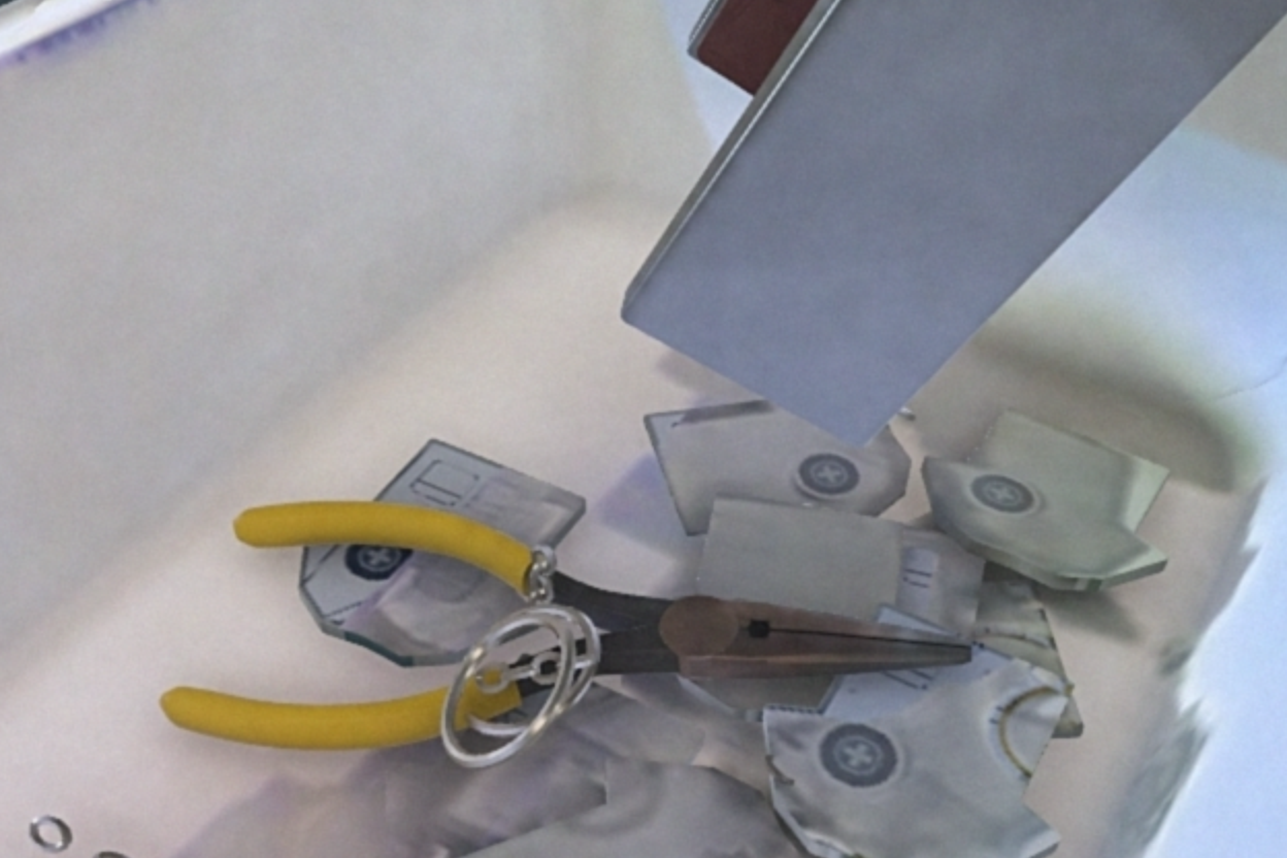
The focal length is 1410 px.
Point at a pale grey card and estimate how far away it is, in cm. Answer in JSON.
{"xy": [941, 823], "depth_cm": 21.5}
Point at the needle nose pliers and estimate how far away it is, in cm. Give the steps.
Pixel: (801, 640)
Edge pixels: (751, 680), (763, 602)
Apparent span = √((763 − 751)² + (680 − 602)²) = 79 px
True span ≈ 1.4 cm
Depth = focal length × true span / apparent span = 1410 × 1.4 / 79 = 25.0 cm
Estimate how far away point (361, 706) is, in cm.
22.5
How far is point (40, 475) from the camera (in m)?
0.238
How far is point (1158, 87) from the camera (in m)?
0.087
